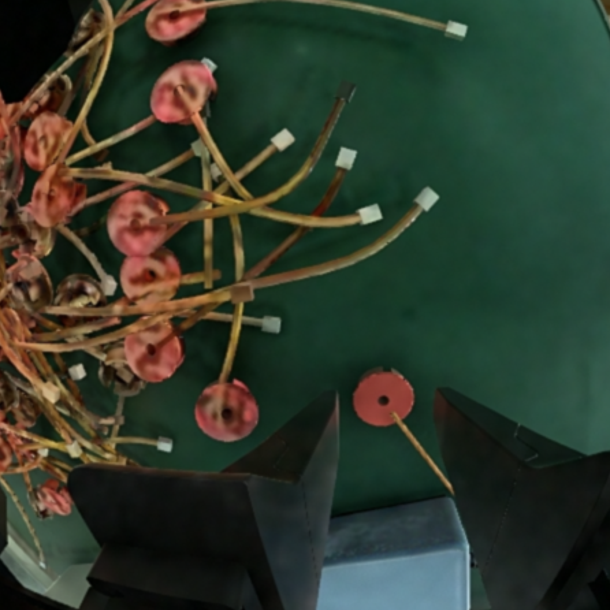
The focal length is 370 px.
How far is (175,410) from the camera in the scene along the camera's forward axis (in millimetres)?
129

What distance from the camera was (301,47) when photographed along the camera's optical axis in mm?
94

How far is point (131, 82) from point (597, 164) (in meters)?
0.156

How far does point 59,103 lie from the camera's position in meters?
0.095

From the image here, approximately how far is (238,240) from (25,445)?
0.396ft

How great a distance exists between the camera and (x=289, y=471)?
59mm

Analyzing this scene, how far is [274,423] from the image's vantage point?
0.126 m

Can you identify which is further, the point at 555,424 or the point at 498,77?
the point at 555,424

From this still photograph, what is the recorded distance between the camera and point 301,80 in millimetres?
97

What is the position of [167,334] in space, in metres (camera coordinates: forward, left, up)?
(0.102, 0.040, -0.007)

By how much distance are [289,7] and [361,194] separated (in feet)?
0.222

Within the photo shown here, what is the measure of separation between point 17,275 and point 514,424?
143mm

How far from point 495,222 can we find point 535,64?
0.058 meters

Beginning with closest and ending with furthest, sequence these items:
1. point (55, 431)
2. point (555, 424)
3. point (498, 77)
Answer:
point (498, 77), point (555, 424), point (55, 431)

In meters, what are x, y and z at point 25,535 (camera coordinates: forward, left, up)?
(0.175, 0.212, -0.148)

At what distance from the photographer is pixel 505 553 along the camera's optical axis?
53 millimetres

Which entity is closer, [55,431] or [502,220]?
[502,220]

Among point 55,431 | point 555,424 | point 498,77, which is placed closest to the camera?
point 498,77

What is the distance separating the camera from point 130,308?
9.4 centimetres

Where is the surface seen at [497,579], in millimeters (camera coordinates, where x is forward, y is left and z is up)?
(54, -40, -58)

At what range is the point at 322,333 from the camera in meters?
0.116

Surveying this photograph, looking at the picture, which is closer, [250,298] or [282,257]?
[250,298]

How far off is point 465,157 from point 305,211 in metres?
0.050
